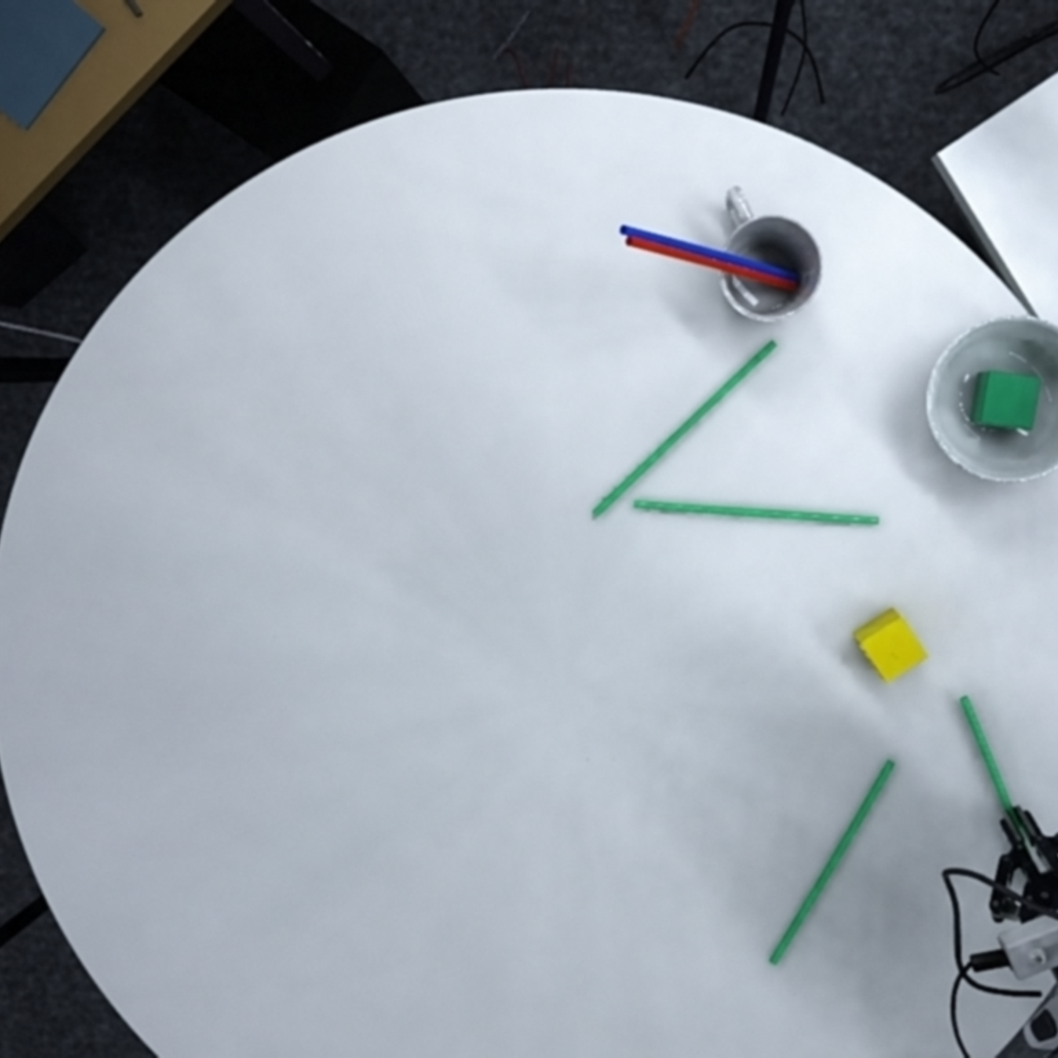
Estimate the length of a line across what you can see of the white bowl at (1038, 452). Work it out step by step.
Actual span ≈ 15.2 cm
Opposite edges: (1012, 315), (1012, 481)
Span in the image = 481 - 315 = 166 px
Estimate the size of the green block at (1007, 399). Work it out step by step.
Actual span ≈ 6.1 cm
Opposite edges: (974, 395), (1037, 404)
Span in the image = √((1037 - 974)² + (404 - 395)²) = 64 px
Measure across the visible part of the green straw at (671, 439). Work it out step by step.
Actual span ≈ 24.6 cm
Opposite edges: (595, 513), (775, 341)
Span in the image = √((775 - 595)² + (513 - 341)²) = 249 px
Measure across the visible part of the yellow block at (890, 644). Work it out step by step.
Actual span ≈ 6.4 cm
Opposite edges: (873, 618), (907, 670)
Span in the image = √((907 - 873)² + (670 - 618)²) = 62 px
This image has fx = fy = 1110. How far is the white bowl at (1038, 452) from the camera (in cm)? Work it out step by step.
Depth = focal length × actual span / span in the image = 1110 × 15.2 / 166 = 101.6 cm
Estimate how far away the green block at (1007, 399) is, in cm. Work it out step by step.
Depth = focal length × actual span / span in the image = 1110 × 6.1 / 64 = 105.8 cm
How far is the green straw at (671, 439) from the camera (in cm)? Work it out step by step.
Depth = focal length × actual span / span in the image = 1110 × 24.6 / 249 = 109.7 cm
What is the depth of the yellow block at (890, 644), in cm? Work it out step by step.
Depth = focal length × actual span / span in the image = 1110 × 6.4 / 62 = 114.6 cm
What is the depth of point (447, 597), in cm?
113.5
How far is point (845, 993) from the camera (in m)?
1.175
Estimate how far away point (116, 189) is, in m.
1.816
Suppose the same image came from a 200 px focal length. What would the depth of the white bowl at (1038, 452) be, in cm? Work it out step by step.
Depth = focal length × actual span / span in the image = 200 × 15.2 / 166 = 18.3 cm
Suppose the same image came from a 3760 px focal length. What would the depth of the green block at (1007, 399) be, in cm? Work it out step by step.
Depth = focal length × actual span / span in the image = 3760 × 6.1 / 64 = 358.4 cm
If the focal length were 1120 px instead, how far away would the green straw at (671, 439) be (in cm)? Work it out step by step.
Depth = focal length × actual span / span in the image = 1120 × 24.6 / 249 = 110.7 cm
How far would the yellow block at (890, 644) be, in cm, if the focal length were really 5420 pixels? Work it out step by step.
Depth = focal length × actual span / span in the image = 5420 × 6.4 / 62 = 559.5 cm
